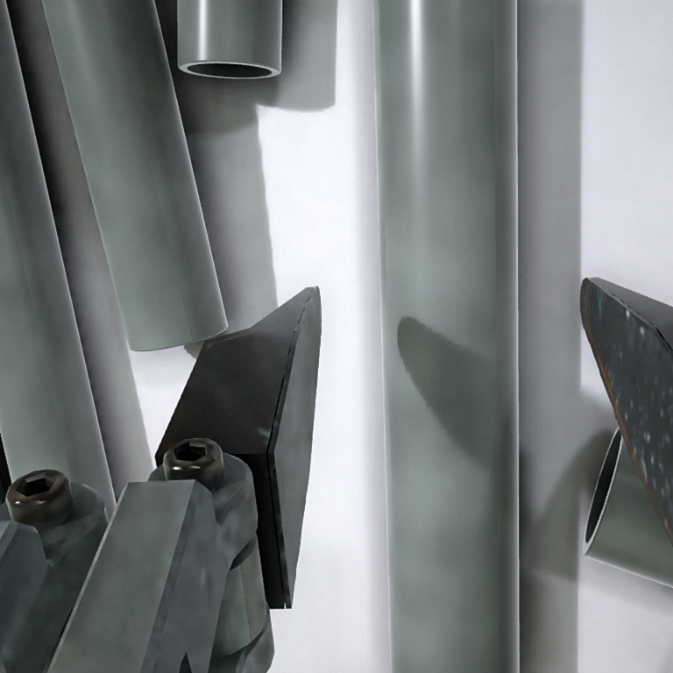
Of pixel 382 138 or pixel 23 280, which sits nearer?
pixel 382 138

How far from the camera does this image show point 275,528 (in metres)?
0.08

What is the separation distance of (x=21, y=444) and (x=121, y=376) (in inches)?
1.11

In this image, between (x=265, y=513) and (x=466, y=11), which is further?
(x=466, y=11)

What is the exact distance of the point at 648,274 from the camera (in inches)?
6.19

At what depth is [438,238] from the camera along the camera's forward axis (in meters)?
0.14

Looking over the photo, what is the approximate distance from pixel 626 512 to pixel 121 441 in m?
0.12

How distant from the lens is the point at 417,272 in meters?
0.14

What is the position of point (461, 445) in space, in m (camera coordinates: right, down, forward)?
(0.023, 0.020, 0.147)

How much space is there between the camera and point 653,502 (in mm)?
99

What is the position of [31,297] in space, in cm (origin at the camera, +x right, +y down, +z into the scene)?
(-6.9, -0.9, 18.1)

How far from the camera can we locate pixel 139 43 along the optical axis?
0.16 meters

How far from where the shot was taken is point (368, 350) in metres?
0.18

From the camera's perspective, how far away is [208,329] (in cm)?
17.0

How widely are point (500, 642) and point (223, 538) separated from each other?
4.14 inches

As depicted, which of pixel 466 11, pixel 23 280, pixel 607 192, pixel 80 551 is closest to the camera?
pixel 80 551

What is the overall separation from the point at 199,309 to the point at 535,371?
2.81 inches
